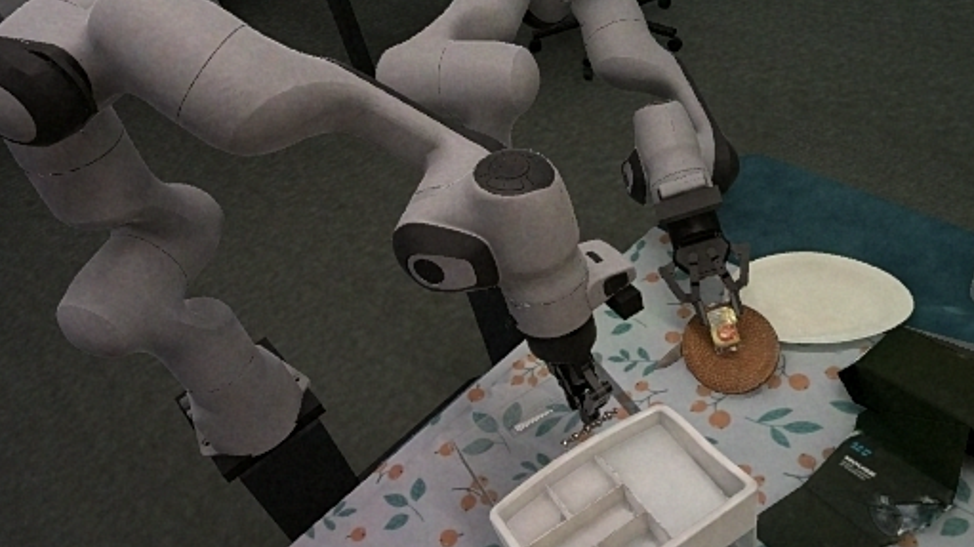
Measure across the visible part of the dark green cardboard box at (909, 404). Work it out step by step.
Physical size ≈ 21.5 cm
Endpoints: (886, 333), (944, 512)
Apparent size = √((944 - 886)² + (512 - 333)²) = 188 px
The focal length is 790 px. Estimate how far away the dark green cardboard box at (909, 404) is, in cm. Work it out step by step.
Depth = focal length · physical size / apparent size = 790 · 21.5 / 188 = 90.3 cm
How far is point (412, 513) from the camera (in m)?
1.060
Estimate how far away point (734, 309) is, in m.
1.098
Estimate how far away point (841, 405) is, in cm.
104.6
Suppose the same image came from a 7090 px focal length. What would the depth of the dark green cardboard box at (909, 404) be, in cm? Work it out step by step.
Depth = focal length · physical size / apparent size = 7090 · 21.5 / 188 = 810.8 cm
